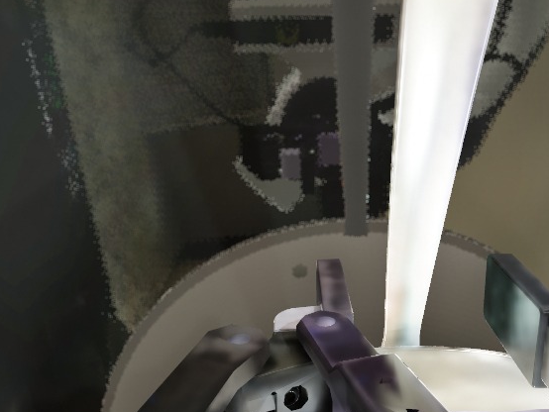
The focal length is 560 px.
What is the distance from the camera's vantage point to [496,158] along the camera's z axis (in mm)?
225

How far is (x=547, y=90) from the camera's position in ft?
0.711

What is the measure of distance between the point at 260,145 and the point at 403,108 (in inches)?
3.84

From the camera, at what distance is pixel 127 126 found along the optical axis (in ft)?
0.740

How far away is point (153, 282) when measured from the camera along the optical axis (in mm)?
246

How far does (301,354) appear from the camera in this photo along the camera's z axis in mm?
120

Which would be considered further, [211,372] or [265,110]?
[265,110]

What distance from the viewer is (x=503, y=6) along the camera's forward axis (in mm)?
208

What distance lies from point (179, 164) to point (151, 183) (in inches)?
0.58

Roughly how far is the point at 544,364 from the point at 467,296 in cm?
11.6

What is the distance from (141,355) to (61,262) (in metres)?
0.055

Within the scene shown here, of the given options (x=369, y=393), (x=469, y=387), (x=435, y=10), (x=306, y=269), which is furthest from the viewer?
(x=306, y=269)

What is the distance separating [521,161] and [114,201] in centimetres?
17.0

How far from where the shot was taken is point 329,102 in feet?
0.723

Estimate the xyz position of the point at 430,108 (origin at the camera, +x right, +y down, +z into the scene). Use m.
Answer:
(0.040, -0.025, 0.138)

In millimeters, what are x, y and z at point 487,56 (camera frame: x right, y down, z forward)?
(84, -59, 213)

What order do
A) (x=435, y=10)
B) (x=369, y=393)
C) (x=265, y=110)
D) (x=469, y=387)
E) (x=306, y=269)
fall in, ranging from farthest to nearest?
1. (x=306, y=269)
2. (x=265, y=110)
3. (x=469, y=387)
4. (x=435, y=10)
5. (x=369, y=393)

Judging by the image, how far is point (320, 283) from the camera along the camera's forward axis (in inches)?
5.79

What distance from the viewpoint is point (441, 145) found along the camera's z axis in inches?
5.68

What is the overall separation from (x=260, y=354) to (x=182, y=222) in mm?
131

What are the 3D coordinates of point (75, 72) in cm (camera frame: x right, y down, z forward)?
(-7.8, -5.2, 22.0)

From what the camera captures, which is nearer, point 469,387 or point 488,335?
point 469,387

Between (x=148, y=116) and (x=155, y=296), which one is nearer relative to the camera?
(x=148, y=116)
